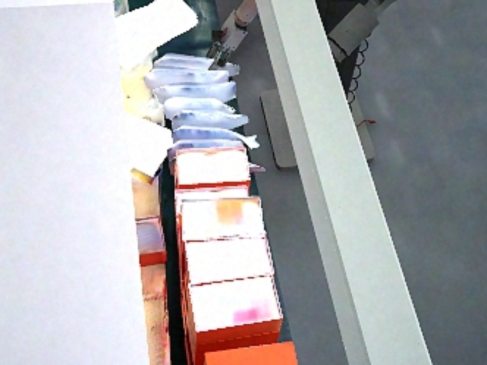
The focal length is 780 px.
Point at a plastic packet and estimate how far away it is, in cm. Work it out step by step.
Position in the image: (179, 62)
Edge pixels: (160, 59), (210, 63)
Apparent size = √((210 - 160)² + (63 - 59)²) = 50 px
Physical size ≈ 15.2 cm
Depth = focal length · physical size / apparent size = 780 · 15.2 / 50 = 237.1 cm
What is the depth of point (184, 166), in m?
1.991
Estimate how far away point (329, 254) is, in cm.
80.7
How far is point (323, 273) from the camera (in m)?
2.924
